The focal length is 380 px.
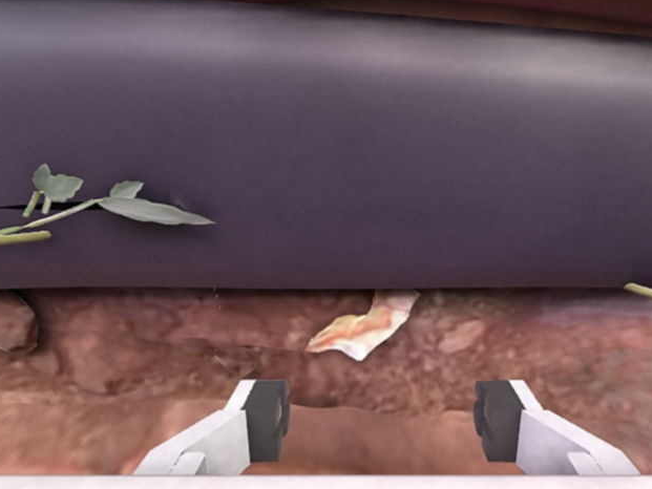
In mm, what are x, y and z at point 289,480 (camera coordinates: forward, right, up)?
(75, -6, -46)

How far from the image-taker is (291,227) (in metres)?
0.173

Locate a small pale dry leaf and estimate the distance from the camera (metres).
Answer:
(378, 321), 0.193 metres

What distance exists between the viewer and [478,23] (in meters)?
0.151

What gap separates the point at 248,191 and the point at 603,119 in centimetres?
15.4

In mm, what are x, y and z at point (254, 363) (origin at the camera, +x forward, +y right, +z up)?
(207, -35, -62)

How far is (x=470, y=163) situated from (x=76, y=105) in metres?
0.166

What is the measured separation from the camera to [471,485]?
2.73 inches

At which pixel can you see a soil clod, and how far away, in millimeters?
(5,319), 214 millimeters

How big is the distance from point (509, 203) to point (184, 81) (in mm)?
146

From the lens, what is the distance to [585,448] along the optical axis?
0.084m

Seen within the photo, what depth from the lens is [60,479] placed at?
0.267 feet

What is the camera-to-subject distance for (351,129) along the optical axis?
161 millimetres

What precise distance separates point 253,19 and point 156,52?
0.135ft

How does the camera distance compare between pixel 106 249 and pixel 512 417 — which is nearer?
pixel 512 417

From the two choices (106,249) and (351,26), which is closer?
(351,26)

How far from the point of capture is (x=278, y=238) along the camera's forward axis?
0.175m

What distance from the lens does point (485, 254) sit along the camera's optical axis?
0.165 meters
